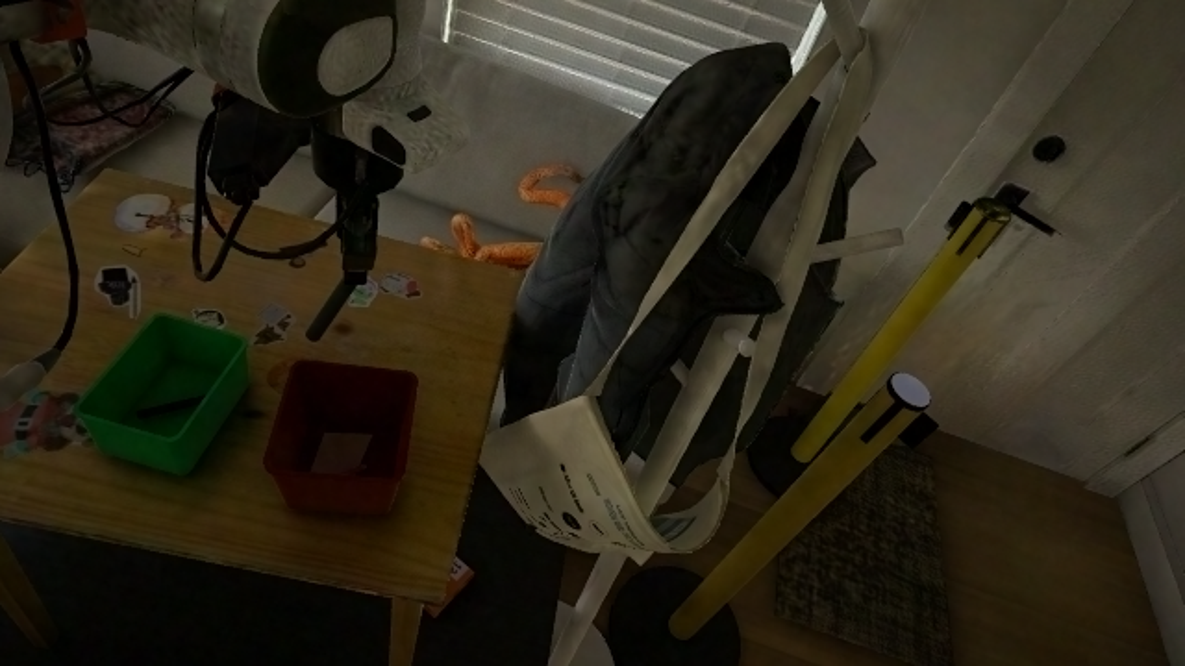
Question: Could you estimate how far the white coat rack at (669, 448) is from the camera?
Answer: 36.5 inches

Question: Determine whether the red tub at (286, 457) is narrower than 3.8 inches. Reply YES or NO.
Answer: NO

Question: depth of the white bag at (584, 511)
Answer: 34.8 inches

Question: Which is nearer to the camera, would you say: the barrier post at (686, 631) or the red tub at (286, 457)?
Answer: the red tub

